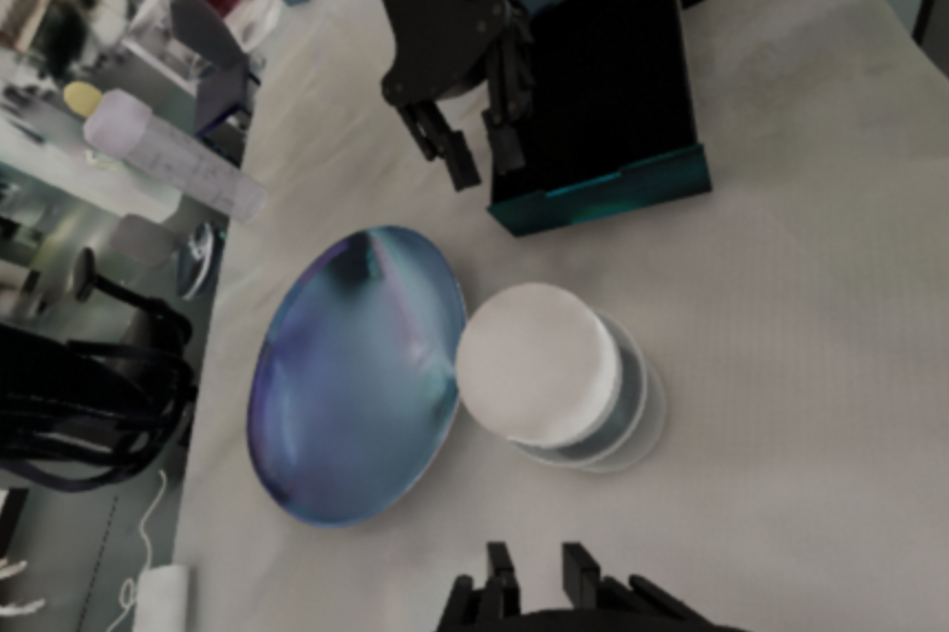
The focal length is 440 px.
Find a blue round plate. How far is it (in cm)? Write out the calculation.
Pixel: (345, 425)
Edge pixels: (310, 525), (408, 229)
Span in pixels = sqrt((408 - 310)^2 + (525 - 229)^2) = 312 px
True span ≈ 24.9 cm
Depth = focal length * true span / span in pixels = 440 * 24.9 / 312 = 35.1 cm
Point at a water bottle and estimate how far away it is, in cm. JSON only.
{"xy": [226, 180], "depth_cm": 58.0}
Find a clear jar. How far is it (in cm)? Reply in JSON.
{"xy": [634, 416], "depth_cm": 19.0}
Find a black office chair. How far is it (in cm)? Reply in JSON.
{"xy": [7, 396], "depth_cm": 107.2}
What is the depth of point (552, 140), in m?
0.341
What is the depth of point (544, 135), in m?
0.347
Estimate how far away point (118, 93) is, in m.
0.489
